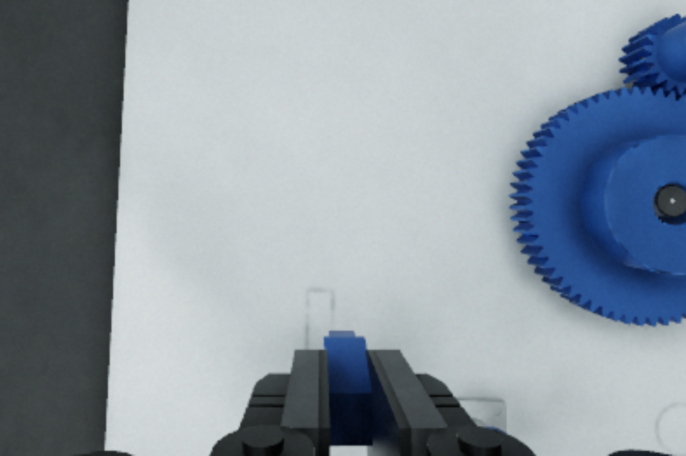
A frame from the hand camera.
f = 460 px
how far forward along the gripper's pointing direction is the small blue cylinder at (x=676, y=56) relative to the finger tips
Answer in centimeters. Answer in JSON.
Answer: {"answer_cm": 2.0}
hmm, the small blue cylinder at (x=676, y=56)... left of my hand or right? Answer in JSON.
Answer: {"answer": "right"}
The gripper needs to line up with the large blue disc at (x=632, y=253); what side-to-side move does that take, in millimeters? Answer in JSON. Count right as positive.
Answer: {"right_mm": 69}
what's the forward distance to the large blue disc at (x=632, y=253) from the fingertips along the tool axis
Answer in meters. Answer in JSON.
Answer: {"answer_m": 0.017}
